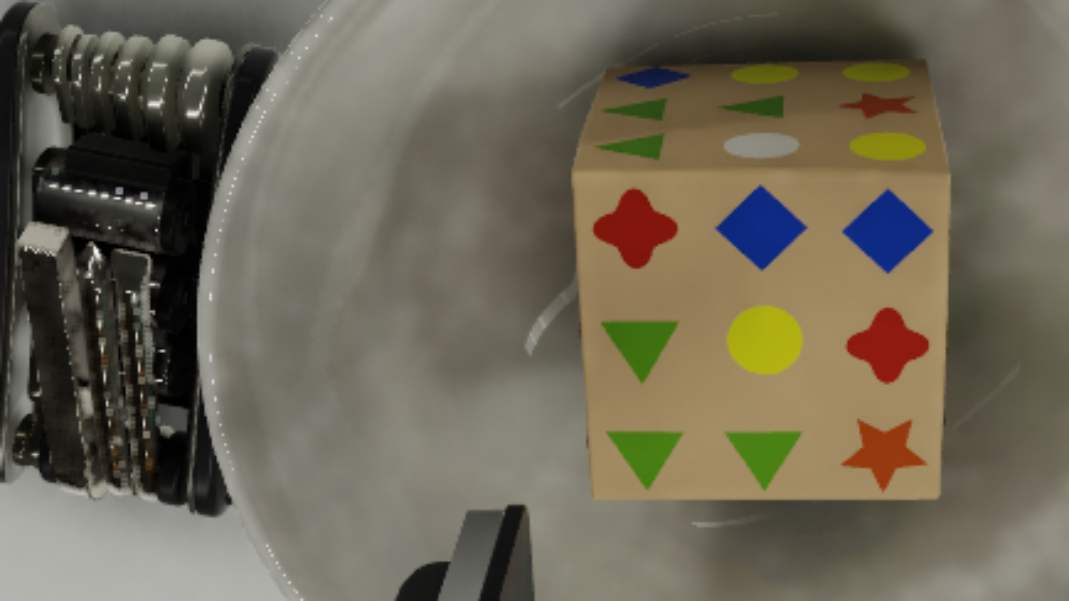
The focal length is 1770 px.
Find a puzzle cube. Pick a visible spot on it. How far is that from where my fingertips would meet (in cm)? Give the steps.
Where the fingertips would meet: pixel (823, 548), depth ~ 21.8 cm
Puzzle cube: pixel (722, 321), depth ~ 25.7 cm
Forward = object depth - fingertip depth = 25.7 - 21.8 = 3.9 cm
Right of the fingertips ~ -1.4 cm
Down from the fingertips ~ -3.0 cm
Straight-line distance = sqrt(forward**2 + right**2 + down**2) = sqrt(3.9**2 + (-1.4)**2 + (-3.0)**2) = 5.1 cm
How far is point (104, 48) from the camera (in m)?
0.281
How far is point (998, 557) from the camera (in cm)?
30.4
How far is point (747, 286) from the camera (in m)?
0.255
